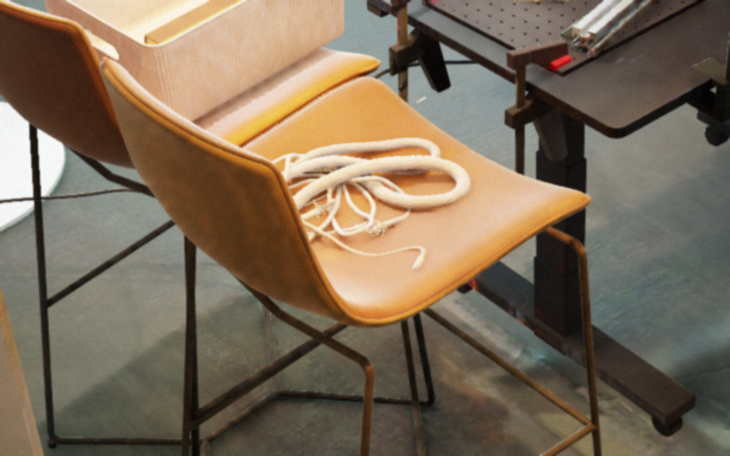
Compute the depth of the orange chair at <259, 214> in camera coordinates. (Unit: meters) Format: JSON -> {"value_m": 1.78}
Compute the depth of the thick white rope at <329, 180> in camera coordinates. (Unit: meters) Format: JSON -> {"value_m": 2.13}
Compute the depth of the short white cord at <325, 207> in camera coordinates. (Unit: meters) Format: JSON -> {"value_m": 2.11}
Compute the depth of the spot at pixel <0, 40> in camera coordinates. (Unit: meters) Format: JSON -> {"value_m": 2.14}
Compute the depth of the spot at pixel <13, 34> in camera coordinates. (Unit: meters) Format: JSON -> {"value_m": 2.09}
Compute the depth of the spot at pixel <48, 95> in camera coordinates. (Unit: meters) Format: JSON -> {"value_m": 2.13}
Camera-to-spot at pixel <445, 166> range in meters? Format: JSON -> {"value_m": 2.15}
